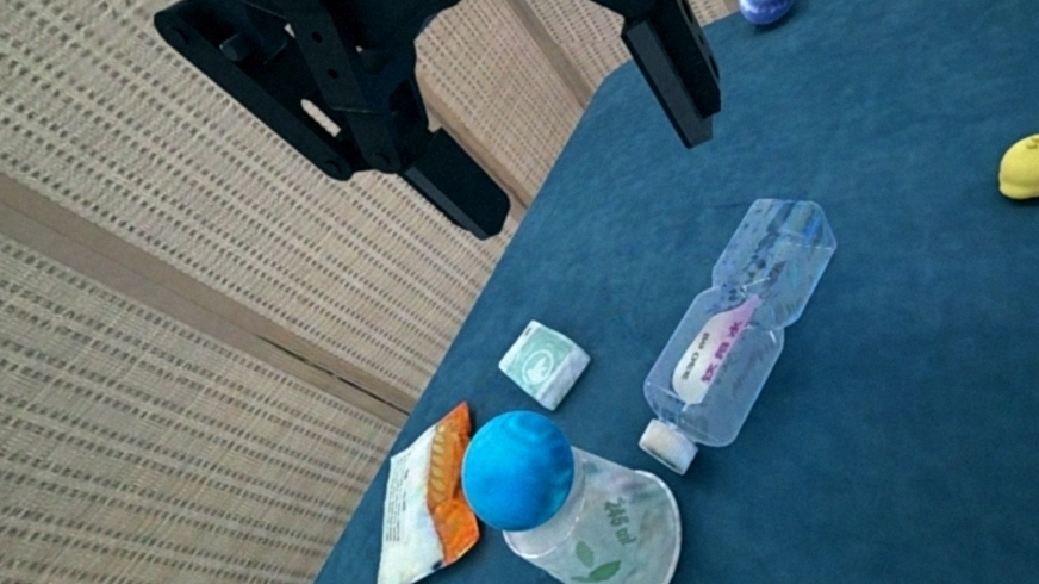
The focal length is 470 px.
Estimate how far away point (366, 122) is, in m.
0.14
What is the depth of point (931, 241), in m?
0.28
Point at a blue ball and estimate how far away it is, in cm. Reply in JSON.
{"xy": [537, 476], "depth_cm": 19.5}
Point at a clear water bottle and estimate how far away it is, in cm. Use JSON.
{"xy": [748, 317], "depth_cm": 25.9}
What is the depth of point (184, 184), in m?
0.70
